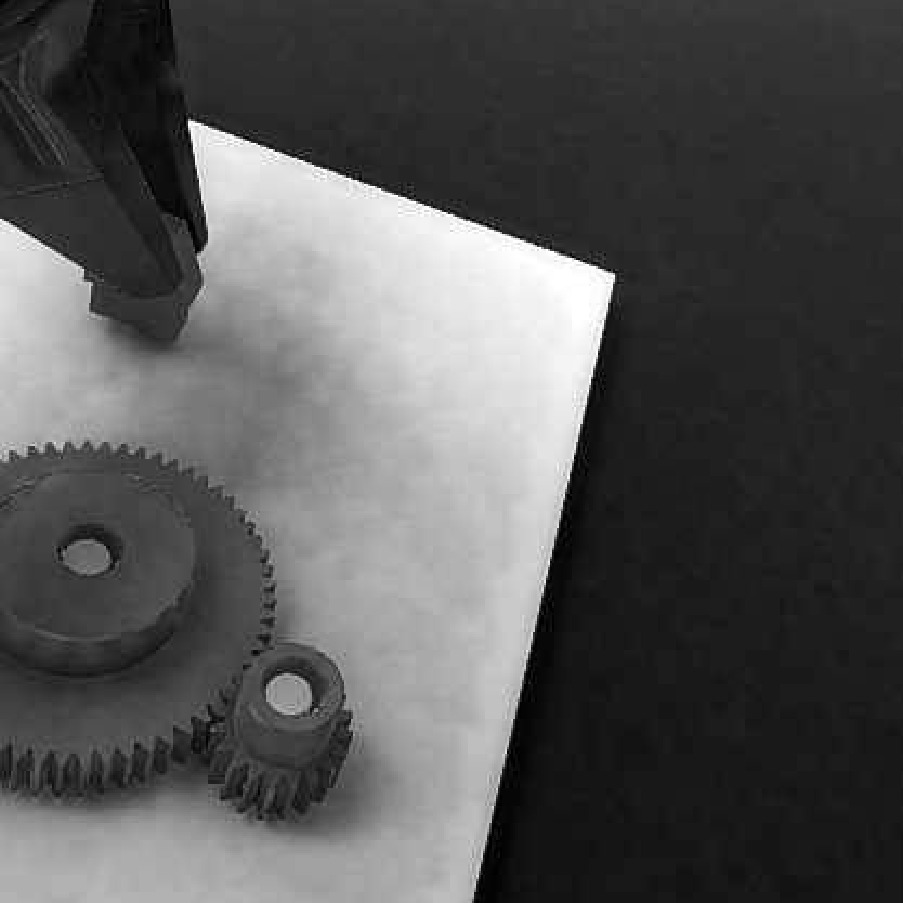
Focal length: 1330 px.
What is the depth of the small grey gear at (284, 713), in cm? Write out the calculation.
Real size ≈ 2.6 cm
Edge pixels: (255, 805), (307, 647)
Size in pixels = √((307 − 255)² + (805 − 647)²) = 166 px
Depth = focal length × real size / size in pixels = 1330 × 2.6 / 166 = 20.8 cm
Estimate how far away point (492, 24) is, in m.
0.427
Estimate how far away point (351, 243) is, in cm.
31.7
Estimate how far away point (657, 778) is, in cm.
24.4
